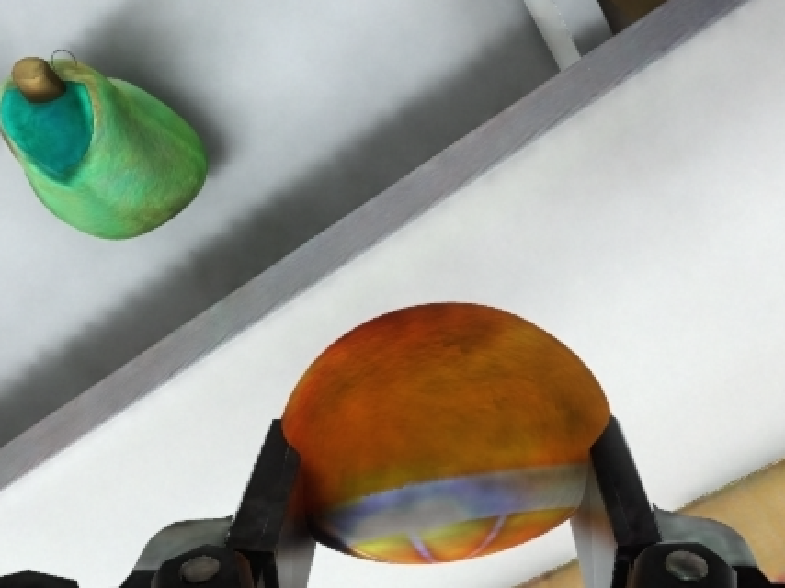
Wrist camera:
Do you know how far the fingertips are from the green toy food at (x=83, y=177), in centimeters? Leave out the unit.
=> 23.9
